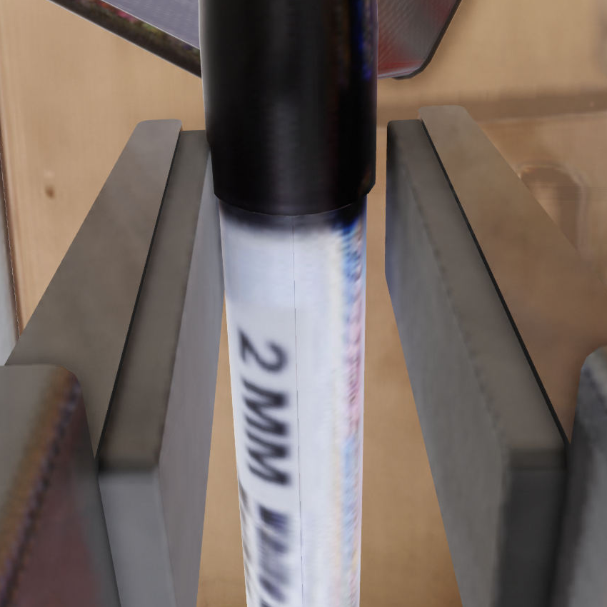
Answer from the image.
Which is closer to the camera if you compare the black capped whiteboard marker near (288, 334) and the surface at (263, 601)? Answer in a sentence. Out of the black capped whiteboard marker near (288, 334) and the surface at (263, 601), closest to the camera is the black capped whiteboard marker near (288, 334).
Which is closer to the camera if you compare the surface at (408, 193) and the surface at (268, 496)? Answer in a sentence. Out of the surface at (408, 193) and the surface at (268, 496), closest to the camera is the surface at (408, 193).
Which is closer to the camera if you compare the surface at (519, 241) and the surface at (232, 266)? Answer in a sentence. Out of the surface at (519, 241) and the surface at (232, 266), closest to the camera is the surface at (519, 241).
